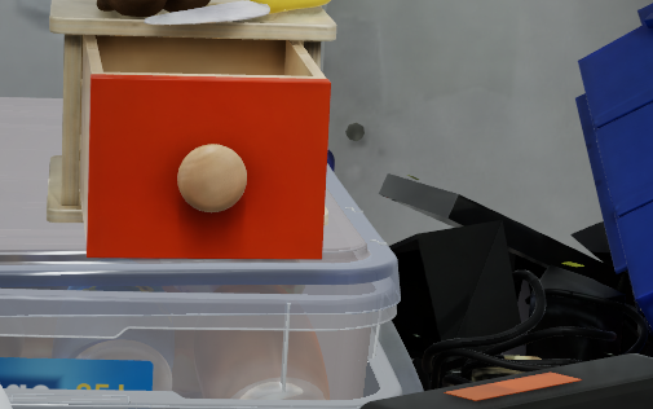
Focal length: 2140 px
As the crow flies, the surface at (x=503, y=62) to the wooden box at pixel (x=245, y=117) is 1.30 m.
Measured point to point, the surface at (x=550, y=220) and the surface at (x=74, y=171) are 1.28 m apart.
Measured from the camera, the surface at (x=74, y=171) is 1.12 m away.
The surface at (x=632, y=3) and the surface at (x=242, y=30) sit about 1.26 m from each other.
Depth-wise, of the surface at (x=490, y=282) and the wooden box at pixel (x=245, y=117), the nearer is the wooden box at pixel (x=245, y=117).
